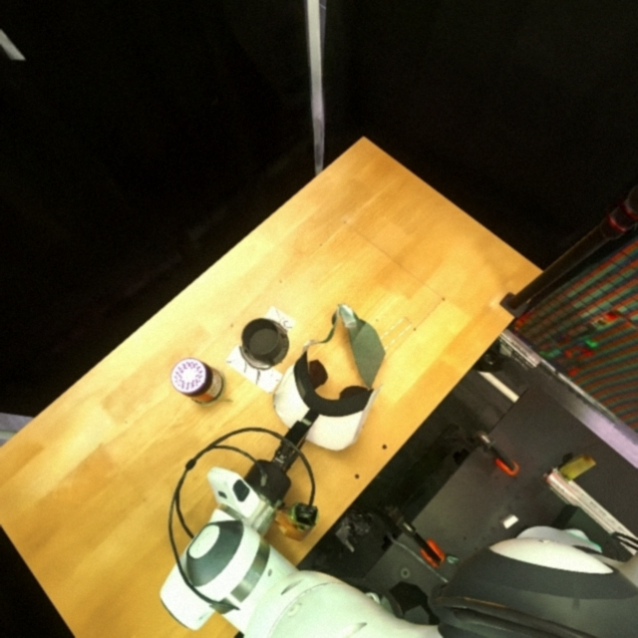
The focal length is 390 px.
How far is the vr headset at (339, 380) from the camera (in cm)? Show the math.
True size ≈ 16.7 cm
Edges: (301, 355), (373, 402)
Size in pixels = √((373 − 301)² + (402 − 355)²) = 86 px
Depth = focal length × true size ÷ size in pixels = 390 × 16.7 ÷ 86 = 75.7 cm
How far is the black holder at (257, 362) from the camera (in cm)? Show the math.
True size ≈ 16.6 cm
Edges: (246, 377), (286, 315)
Size in pixels = √((286 − 246)² + (377 − 315)²) = 74 px
Depth = focal length × true size ÷ size in pixels = 390 × 16.6 ÷ 74 = 87.5 cm
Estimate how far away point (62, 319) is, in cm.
108.3
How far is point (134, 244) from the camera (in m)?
1.032
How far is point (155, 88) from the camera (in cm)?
82.9
